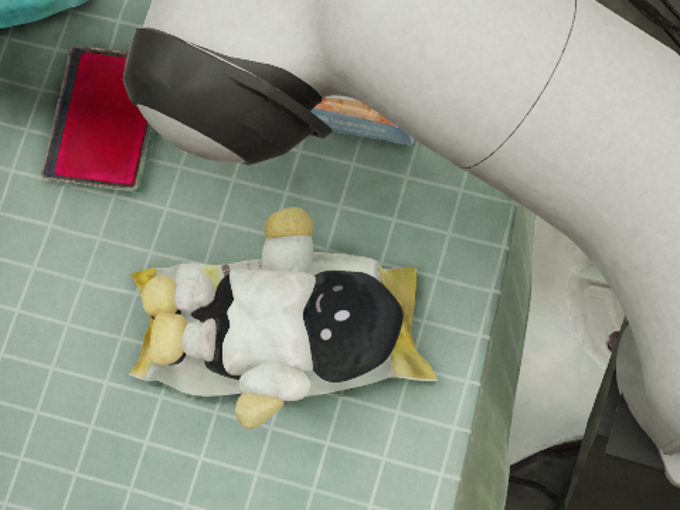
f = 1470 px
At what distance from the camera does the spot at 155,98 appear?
77.3 cm
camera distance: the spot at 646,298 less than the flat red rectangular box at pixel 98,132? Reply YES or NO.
YES
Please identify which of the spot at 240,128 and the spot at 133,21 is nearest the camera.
The spot at 240,128
